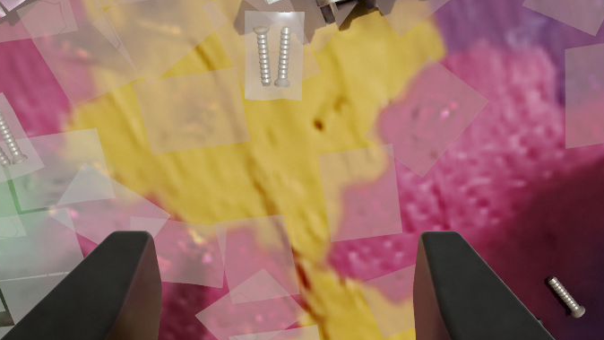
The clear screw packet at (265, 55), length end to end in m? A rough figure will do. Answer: 0.02
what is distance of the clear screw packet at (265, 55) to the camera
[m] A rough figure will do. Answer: 0.19
